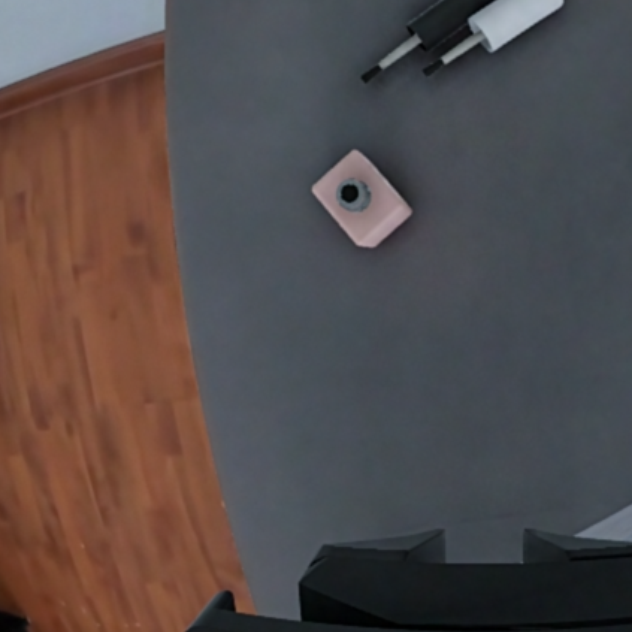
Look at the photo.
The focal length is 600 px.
* **direct distance the black brush cap seen at (445, 14)–the spot at pixel (78, 181):** 43 in
* **the pink square bottle seen at (348, 184) range from camera:** 9 in
* **distant one of the spot at pixel (586, 256), the spot at pixel (226, 372):** The spot at pixel (226, 372)
* **range to the black brush cap seen at (445, 14):** 9 in
* **depth order the spot at pixel (63, 97) vs the spot at pixel (196, 8) - farther:** The spot at pixel (63, 97)
* **sensor-to-spot at pixel (78, 181) distance:** 46 in
* **the pink square bottle seen at (348, 184) to the spot at pixel (63, 97) dist:** 46 in
